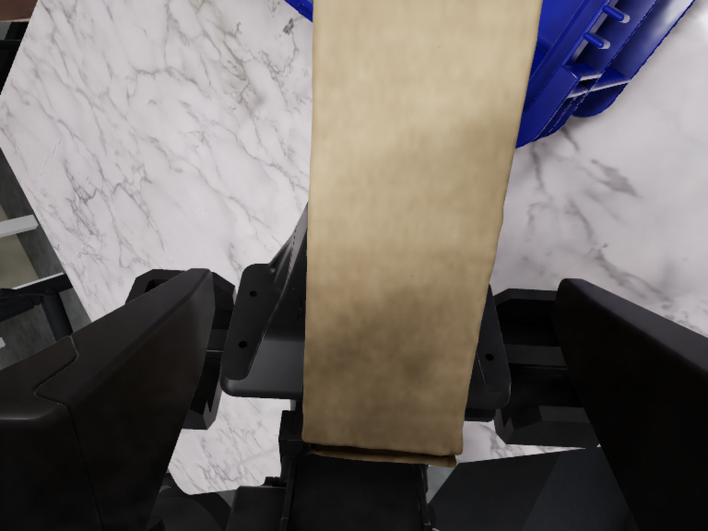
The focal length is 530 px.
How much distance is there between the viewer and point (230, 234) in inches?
23.33

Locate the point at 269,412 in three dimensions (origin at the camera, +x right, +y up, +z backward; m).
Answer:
(-0.105, -0.183, -0.656)

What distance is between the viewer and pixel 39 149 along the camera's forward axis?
0.801 meters

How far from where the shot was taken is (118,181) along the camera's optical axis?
0.696 meters

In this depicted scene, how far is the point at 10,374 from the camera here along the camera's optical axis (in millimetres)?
65

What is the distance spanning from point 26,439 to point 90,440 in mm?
13

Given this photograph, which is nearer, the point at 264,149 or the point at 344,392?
the point at 344,392

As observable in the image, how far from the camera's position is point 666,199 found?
1.078 feet

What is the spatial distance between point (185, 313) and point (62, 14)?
28.63 inches

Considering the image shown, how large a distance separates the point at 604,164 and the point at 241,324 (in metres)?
0.269

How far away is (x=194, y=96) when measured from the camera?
556mm

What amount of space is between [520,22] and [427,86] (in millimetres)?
15

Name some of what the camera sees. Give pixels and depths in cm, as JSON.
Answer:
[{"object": "flat brown cardboard package", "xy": [368, 382], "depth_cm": 10.1}]

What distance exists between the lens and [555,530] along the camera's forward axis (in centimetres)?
53.3

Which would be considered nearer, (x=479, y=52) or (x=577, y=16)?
(x=479, y=52)

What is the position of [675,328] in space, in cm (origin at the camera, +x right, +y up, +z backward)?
(5.3, -1.0, -8.7)

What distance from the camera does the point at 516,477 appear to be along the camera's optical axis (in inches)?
23.03
